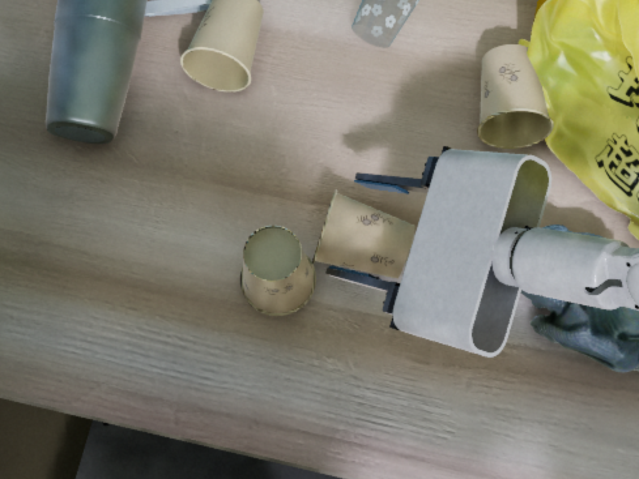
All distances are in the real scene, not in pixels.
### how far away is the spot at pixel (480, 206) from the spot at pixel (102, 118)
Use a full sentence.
The spot at pixel (102, 118) and the spot at pixel (480, 206) sit about 15.7 inches from each other.

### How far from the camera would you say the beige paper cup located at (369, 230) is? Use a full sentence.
From where the picture was taken, the beige paper cup located at (369, 230) is about 43.0 inches away.

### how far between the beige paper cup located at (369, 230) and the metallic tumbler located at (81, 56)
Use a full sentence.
A string stretched from the beige paper cup located at (369, 230) to the metallic tumbler located at (81, 56) would measure 12.8 inches.

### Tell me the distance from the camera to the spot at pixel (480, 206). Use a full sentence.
The camera is separated from the spot at pixel (480, 206) by 37.3 inches.

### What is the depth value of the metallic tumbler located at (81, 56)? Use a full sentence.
The camera is separated from the metallic tumbler located at (81, 56) by 44.8 inches.

